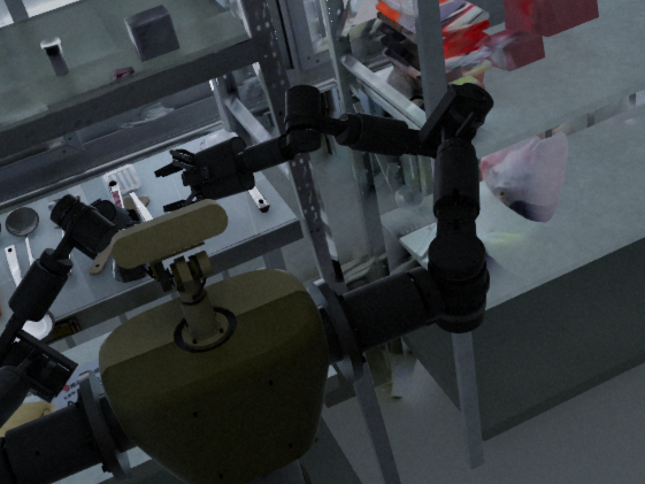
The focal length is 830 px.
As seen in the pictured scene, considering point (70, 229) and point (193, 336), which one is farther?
point (70, 229)

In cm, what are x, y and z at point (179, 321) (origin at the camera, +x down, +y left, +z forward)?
(11.4, 20.4, 118.2)

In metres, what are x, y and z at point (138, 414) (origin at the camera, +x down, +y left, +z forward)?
(0.227, 0.242, 1.082)

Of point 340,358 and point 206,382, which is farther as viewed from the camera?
point 340,358

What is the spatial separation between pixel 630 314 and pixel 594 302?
116 millimetres

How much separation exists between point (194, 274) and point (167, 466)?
0.947ft

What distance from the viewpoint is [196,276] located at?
1.086 metres

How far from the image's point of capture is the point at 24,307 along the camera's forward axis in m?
1.401

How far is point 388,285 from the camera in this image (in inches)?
48.99

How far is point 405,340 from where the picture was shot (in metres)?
2.792

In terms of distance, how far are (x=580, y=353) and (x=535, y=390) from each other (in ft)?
0.663

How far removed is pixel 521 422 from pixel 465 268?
1.393m

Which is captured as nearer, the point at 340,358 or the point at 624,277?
the point at 340,358

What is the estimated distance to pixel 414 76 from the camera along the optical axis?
6.728 ft

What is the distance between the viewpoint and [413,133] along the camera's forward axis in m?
1.502

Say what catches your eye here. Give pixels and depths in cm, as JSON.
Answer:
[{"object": "plain steel ladle", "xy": [24, 224], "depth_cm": 191.9}, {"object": "steel slotted turner", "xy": [139, 207], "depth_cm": 184.6}, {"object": "grey carton", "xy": [146, 35], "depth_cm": 146.6}]

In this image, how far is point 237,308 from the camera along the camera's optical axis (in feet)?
3.874

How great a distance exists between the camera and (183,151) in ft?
5.111
